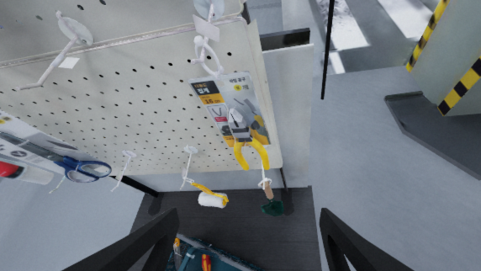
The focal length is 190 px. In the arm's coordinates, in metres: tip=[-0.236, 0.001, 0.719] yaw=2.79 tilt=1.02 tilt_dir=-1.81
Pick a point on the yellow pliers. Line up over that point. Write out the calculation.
Yellow pliers: pixel (230, 113)
Going straight down, the gripper lands at: (293, 256)
Gap right in the picture: about -0.037 m
Gap up in the picture: about 0.124 m
Picture right, in the arm's axes = (cos(yaw), sin(yaw)) = (cos(2.79), sin(2.79)) = (-0.939, 0.344)
Picture up, in the arm's axes = (-sin(yaw), cos(yaw)) = (-0.344, -0.939)
Move = gap right * picture right + gap up * picture up = -0.037 * (-0.939, 0.344) + 0.124 * (-0.344, -0.939) = (-0.008, -0.129) m
Target = tip + move = (-0.236, 0.001) + (-0.008, -0.129) = (-0.244, -0.128) m
Length of the move = sqrt((-0.008)^2 + (-0.129)^2) = 0.129 m
Lined up to begin with (within 0.02 m)? 0.129 >= 0.02, so no
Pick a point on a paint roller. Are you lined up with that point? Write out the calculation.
Paint roller: pixel (220, 202)
Going straight down, the gripper lands at: (293, 256)
Gap right in the picture: about -0.183 m
Gap up in the picture: about 0.121 m
Picture right, in the arm's axes = (cos(yaw), sin(yaw)) = (cos(2.79), sin(2.79)) = (-0.939, 0.344)
Picture up, in the arm's axes = (-sin(yaw), cos(yaw)) = (-0.344, -0.939)
Move = gap right * picture right + gap up * picture up = -0.183 * (-0.939, 0.344) + 0.121 * (-0.344, -0.939) = (0.130, -0.177) m
Target = tip + move = (-0.236, 0.001) + (0.130, -0.177) = (-0.106, -0.176) m
Length of the move = sqrt(0.130^2 + (-0.177)^2) = 0.220 m
Lined up (within 0.02 m)? 0.220 >= 0.02, so no
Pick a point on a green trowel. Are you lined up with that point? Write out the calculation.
Green trowel: pixel (268, 208)
Going straight down, the gripper lands at: (293, 256)
Gap right in the picture: about -0.051 m
Gap up in the picture: about 0.108 m
Picture right, in the arm's axes = (cos(yaw), sin(yaw)) = (cos(2.79), sin(2.79)) = (-0.939, 0.344)
Picture up, in the arm's axes = (-sin(yaw), cos(yaw)) = (-0.344, -0.939)
Move = gap right * picture right + gap up * picture up = -0.051 * (-0.939, 0.344) + 0.108 * (-0.344, -0.939) = (0.011, -0.119) m
Target = tip + move = (-0.236, 0.001) + (0.011, -0.119) = (-0.225, -0.118) m
Length of the move = sqrt(0.011^2 + (-0.119)^2) = 0.120 m
Lined up (within 0.02 m)? 0.120 >= 0.02, so no
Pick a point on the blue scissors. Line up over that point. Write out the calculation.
Blue scissors: pixel (23, 139)
Going straight down, the gripper lands at: (293, 256)
Gap right in the picture: about -0.378 m
Gap up in the picture: about 0.135 m
Picture right, in the arm's axes = (cos(yaw), sin(yaw)) = (cos(2.79), sin(2.79)) = (-0.939, 0.344)
Picture up, in the arm's axes = (-sin(yaw), cos(yaw)) = (-0.344, -0.939)
Move = gap right * picture right + gap up * picture up = -0.378 * (-0.939, 0.344) + 0.135 * (-0.344, -0.939) = (0.309, -0.257) m
Target = tip + move = (-0.236, 0.001) + (0.309, -0.257) = (0.073, -0.256) m
Length of the move = sqrt(0.309^2 + (-0.257)^2) = 0.402 m
Lined up to begin with (within 0.02 m)? 0.402 >= 0.02, so no
